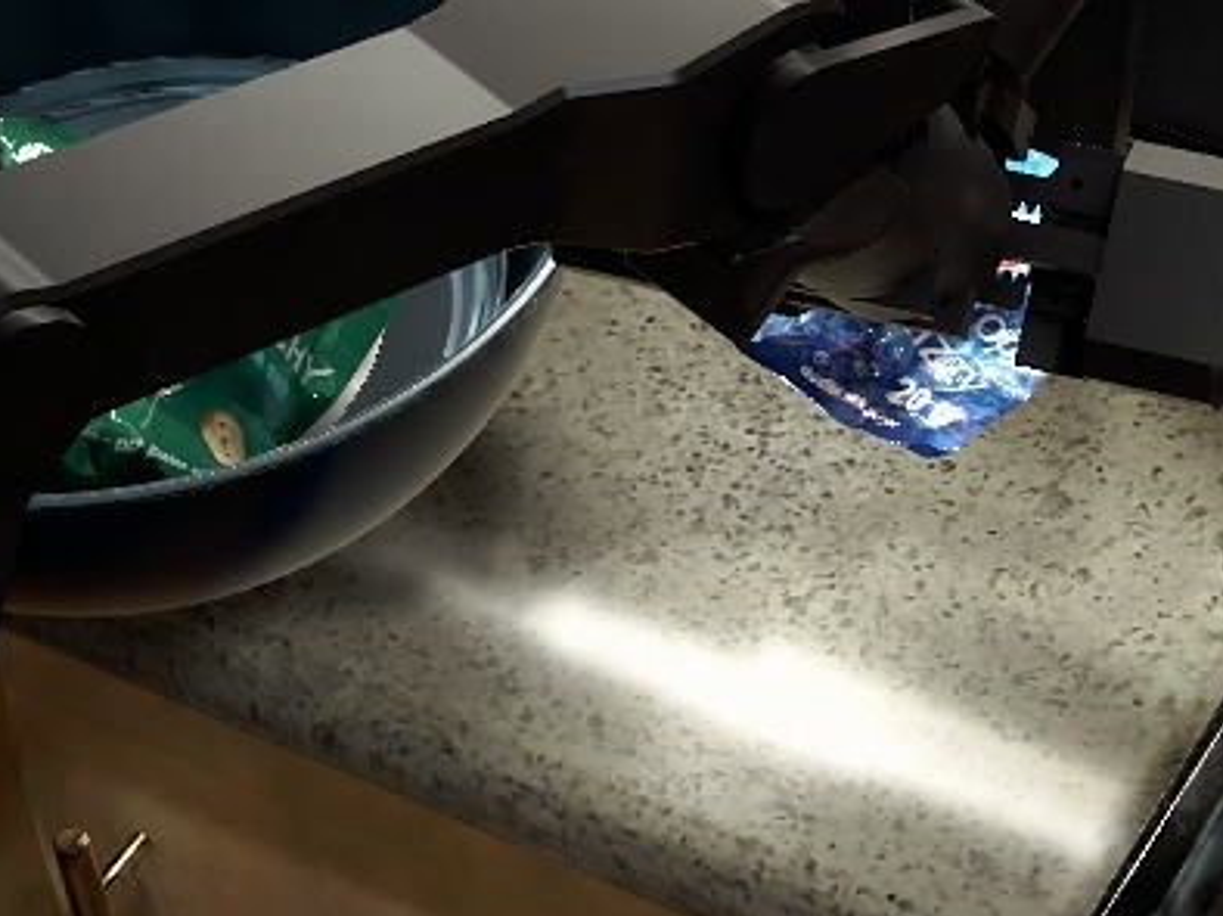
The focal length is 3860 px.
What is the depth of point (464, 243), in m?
0.785
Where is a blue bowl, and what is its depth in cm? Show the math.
Position in the image: (330, 510)
Opposite edges: (15, 611), (539, 340)
Apparent span = sqrt((539 - 15)^2 + (611 - 340)^2) = 590 px
Actual span: about 16.2 cm
Distance from the camera = focal length * actual span / apparent span = 3860 * 16.2 / 590 = 106.0 cm
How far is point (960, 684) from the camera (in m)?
1.143
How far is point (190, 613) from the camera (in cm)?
114.4
